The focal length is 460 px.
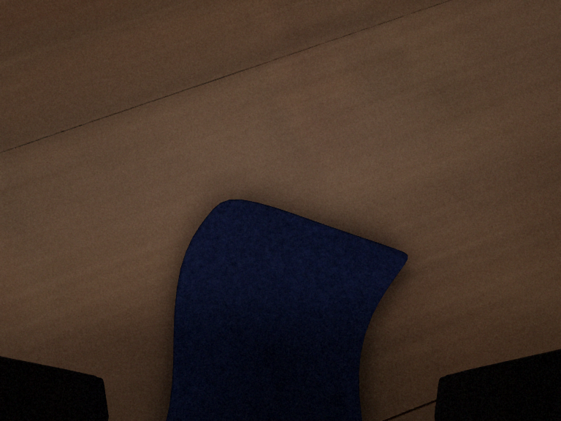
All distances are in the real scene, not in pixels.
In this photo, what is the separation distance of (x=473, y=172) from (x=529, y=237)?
0.033m

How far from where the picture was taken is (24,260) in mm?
180

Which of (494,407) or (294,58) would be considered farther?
(294,58)

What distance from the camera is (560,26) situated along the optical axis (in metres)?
0.195

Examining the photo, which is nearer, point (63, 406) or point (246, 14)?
point (63, 406)

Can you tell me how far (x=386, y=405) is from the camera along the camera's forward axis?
0.549 feet

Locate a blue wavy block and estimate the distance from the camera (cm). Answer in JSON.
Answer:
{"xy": [235, 310], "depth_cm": 15.7}

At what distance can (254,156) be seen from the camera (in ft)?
0.612

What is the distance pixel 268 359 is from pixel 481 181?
108 mm

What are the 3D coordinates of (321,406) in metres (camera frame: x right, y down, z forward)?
(0.014, 0.064, 0.150)

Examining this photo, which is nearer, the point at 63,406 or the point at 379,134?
the point at 63,406

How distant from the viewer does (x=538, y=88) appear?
19.0 cm

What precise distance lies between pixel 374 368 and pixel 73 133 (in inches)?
5.99

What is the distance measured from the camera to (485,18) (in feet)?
0.644

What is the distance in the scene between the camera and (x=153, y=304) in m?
0.176

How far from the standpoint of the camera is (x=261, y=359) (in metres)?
0.153

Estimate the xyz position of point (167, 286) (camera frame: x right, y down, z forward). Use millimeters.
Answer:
(-44, 30, 177)

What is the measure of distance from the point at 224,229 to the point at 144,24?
0.103 metres
